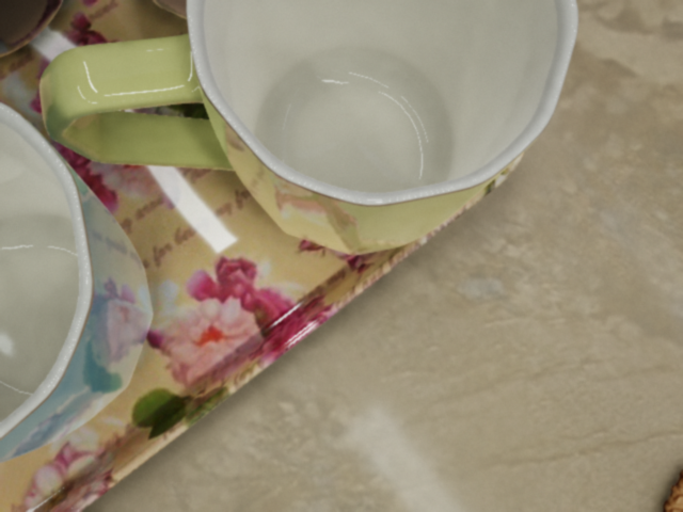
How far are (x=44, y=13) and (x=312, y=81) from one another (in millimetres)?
88

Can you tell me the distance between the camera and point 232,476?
27.0cm

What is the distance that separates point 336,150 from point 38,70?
10.7 centimetres

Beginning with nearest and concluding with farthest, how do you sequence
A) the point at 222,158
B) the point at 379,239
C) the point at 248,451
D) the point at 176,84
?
1. the point at 176,84
2. the point at 379,239
3. the point at 222,158
4. the point at 248,451

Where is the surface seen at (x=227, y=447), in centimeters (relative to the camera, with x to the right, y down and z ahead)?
(-3.8, 6.3, 27.1)

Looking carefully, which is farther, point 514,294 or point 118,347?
point 514,294

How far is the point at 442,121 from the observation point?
10.74 inches

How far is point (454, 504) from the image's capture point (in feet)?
0.89

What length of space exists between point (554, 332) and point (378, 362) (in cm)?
6.2

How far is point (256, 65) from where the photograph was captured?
244 millimetres

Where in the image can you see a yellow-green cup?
(317, 95)

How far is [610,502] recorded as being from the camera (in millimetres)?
275

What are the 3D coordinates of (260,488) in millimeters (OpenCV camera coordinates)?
(-26, 76, 270)

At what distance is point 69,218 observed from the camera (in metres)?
0.26

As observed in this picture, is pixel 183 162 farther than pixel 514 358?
No

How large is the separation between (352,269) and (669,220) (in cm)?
11.5

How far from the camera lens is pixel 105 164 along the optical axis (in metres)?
0.28

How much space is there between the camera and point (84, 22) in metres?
0.29
